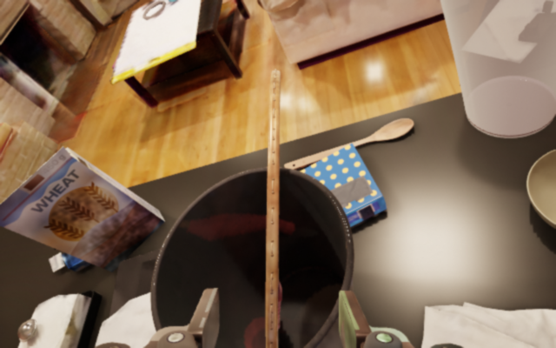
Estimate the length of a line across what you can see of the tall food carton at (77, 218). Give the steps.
Physical size ≈ 19.4 cm
Opposite edges: (57, 249), (107, 175)
Apparent size = √((107 − 57)² + (249 − 175)²) = 89 px
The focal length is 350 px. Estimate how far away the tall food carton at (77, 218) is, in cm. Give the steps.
Distance from the camera = focal length × physical size / apparent size = 350 × 19.4 / 89 = 76.3 cm
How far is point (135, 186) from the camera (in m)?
1.05
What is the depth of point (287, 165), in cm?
85.8
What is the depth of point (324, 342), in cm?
41.6
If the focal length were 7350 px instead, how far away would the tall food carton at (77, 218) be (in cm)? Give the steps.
Distance from the camera = focal length × physical size / apparent size = 7350 × 19.4 / 89 = 1602.1 cm
